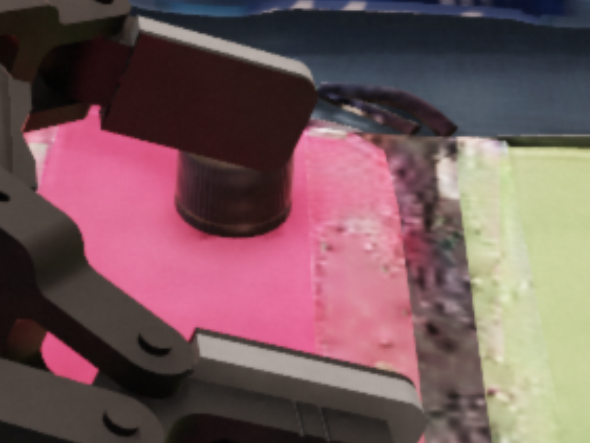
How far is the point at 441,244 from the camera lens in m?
0.471

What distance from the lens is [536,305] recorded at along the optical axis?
0.451 m

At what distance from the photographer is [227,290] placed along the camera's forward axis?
1.480 feet

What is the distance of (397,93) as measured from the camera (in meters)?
0.528

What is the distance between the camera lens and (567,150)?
0.514 metres

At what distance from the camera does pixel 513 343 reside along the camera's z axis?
1.439ft

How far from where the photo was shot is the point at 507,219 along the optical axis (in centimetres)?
48.2
